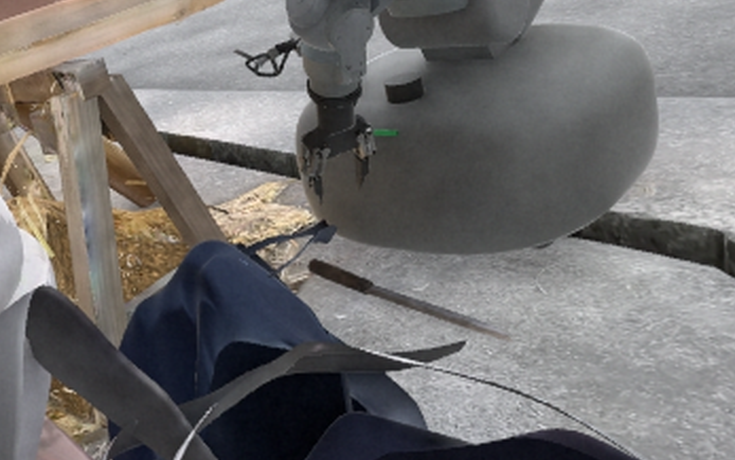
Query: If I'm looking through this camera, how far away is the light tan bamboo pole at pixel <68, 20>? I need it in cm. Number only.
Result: 113.4
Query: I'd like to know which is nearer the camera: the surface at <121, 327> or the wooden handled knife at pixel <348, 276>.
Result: surface at <121, 327>
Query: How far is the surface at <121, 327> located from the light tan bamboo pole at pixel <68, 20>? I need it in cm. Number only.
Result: 42.1
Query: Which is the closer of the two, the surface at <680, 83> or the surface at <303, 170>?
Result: surface at <303, 170>
